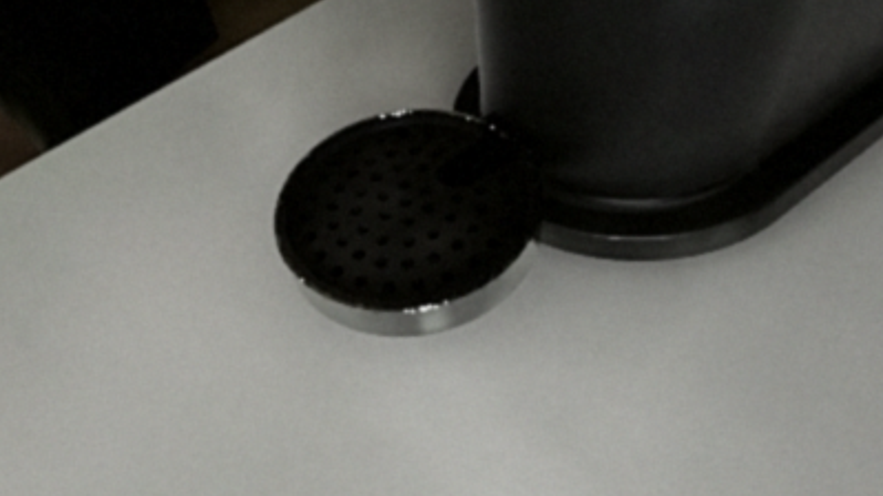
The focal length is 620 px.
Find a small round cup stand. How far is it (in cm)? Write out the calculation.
Location: (368, 222)
Endpoints: (274, 222), (541, 222)
Size in the image = 541 − 274 = 267 px
True size ≈ 8.8 cm
Distance from the camera = focal length × true size ÷ size in the image = 620 × 8.8 ÷ 267 = 20.4 cm
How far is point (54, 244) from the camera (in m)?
0.272
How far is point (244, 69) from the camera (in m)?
0.338
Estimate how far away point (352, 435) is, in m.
0.193
